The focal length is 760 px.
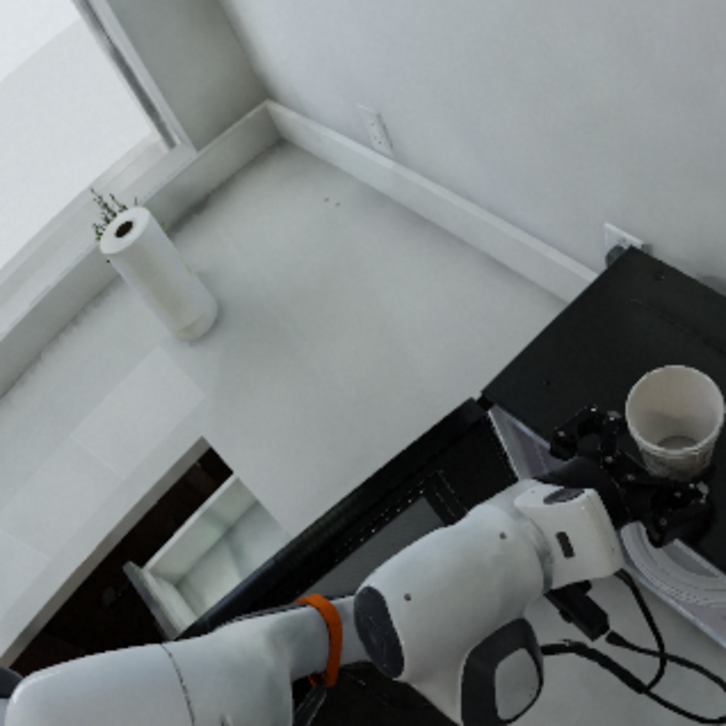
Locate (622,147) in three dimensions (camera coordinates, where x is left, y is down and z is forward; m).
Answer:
(-0.304, -0.271, 0.872)

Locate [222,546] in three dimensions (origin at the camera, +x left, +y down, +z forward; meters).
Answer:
(0.275, 0.340, 1.418)

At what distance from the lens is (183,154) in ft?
5.840

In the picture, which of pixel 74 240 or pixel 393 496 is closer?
pixel 393 496

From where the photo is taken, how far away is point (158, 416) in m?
1.453

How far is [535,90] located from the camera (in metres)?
0.935

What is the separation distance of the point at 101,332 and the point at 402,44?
3.079 feet

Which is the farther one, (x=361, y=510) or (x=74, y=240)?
(x=74, y=240)

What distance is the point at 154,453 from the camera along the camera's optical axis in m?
1.405

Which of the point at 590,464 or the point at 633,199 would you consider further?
the point at 633,199

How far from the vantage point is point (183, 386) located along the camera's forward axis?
1471mm

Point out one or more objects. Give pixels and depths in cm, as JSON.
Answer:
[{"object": "white cylinder", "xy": [133, 240], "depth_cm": 132.7}, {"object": "paper cup", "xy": [690, 418], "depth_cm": 68.5}]

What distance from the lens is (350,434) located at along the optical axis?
1262 mm

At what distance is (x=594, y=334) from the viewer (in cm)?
84.0

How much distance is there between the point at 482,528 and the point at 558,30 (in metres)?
0.589

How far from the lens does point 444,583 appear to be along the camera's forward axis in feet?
1.670

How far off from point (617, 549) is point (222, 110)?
1.520m

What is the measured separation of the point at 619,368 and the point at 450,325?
0.535 metres
